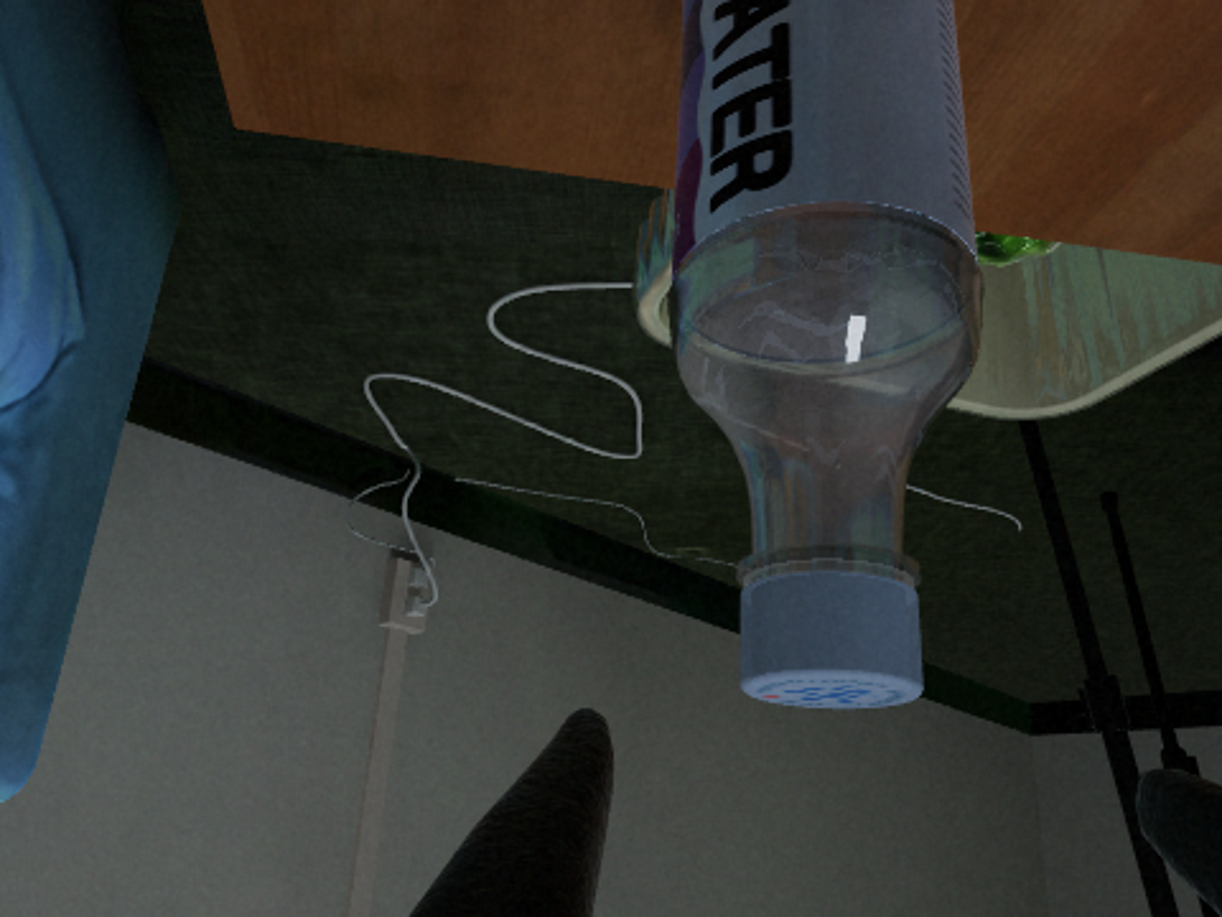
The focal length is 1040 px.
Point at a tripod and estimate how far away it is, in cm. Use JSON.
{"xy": [1095, 701], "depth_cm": 103.3}
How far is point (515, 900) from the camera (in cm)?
9.2
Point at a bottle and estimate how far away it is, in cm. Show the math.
Position in the image: (846, 390)
Edge pixels: (669, 292), (982, 292)
Size in the image = 982 - 669 = 313 px
Physical size ≈ 6.1 cm
Distance = focal length * physical size / size in the image = 1040 * 6.1 / 313 = 20.3 cm
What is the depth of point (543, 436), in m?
1.726
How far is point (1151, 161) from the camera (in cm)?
34.4
